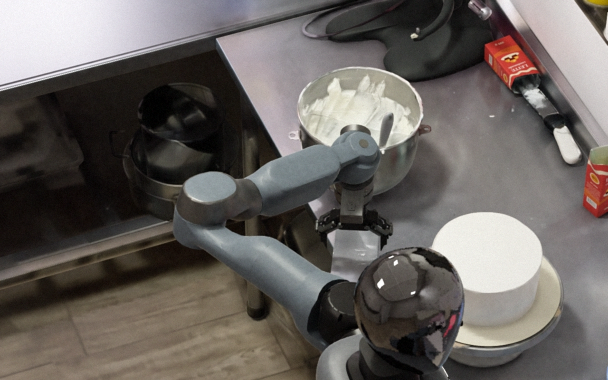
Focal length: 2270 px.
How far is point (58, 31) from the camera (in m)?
4.919
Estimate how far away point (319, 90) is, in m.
4.546
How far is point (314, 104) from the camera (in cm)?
454.5
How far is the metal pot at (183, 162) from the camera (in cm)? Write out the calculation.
True size ≈ 19.5 cm
Opposite edges: (143, 139), (223, 126)
Size in the image = √((223 − 143)² + (139 − 126)²) = 81 px
Distance from the camera = focal length × true size / size in the image = 2270 × 19.5 / 81 = 546.5 cm
